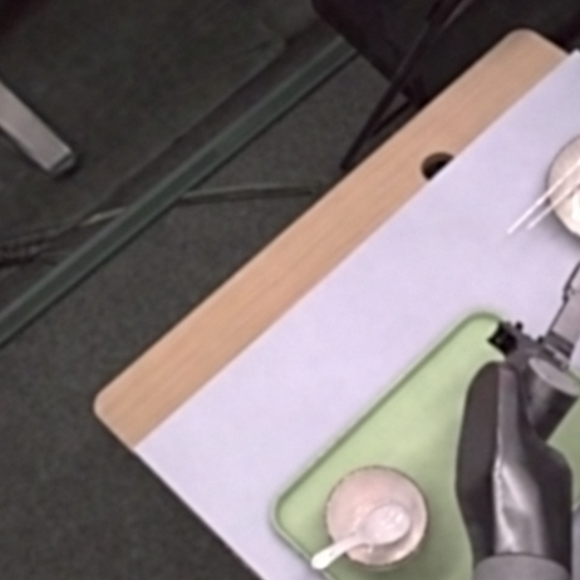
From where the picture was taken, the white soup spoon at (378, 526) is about 1.51 meters away.
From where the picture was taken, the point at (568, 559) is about 1.14 meters away.
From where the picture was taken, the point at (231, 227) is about 2.57 meters away.
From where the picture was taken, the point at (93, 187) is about 2.68 meters away.
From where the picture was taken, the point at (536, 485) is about 1.16 meters away.
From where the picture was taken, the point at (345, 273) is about 1.72 meters away.
